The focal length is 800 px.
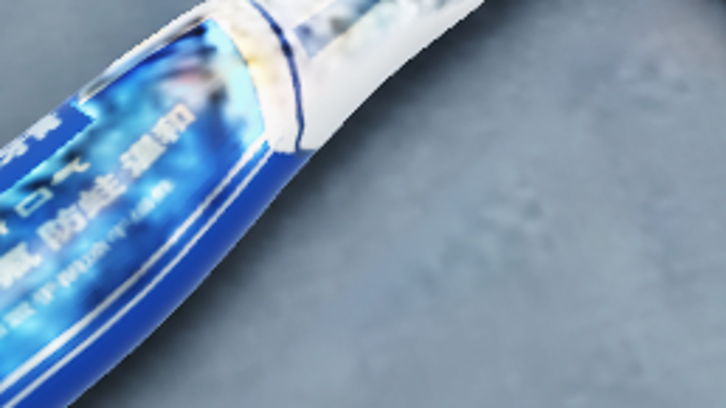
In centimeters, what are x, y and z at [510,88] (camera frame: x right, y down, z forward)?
(3.1, -2.4, 16.5)

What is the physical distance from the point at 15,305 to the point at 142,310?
17 mm

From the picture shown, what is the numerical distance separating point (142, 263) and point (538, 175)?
0.259 feet

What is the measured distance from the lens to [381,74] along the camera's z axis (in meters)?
0.14

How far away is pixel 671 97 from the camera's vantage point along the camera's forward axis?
0.541 feet

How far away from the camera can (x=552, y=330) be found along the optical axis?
0.14 m

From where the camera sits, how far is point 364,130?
159mm

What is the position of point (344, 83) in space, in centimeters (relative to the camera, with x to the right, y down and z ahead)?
(-0.3, -2.0, 12.9)

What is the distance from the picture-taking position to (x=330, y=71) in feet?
0.41

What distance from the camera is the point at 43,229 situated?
109mm

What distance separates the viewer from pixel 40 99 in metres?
0.16

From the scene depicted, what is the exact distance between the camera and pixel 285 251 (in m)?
0.15

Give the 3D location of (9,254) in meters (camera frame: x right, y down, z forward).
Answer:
(-0.046, 0.006, 0.107)

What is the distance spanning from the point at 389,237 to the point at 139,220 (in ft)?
0.17

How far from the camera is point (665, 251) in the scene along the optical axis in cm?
15.0
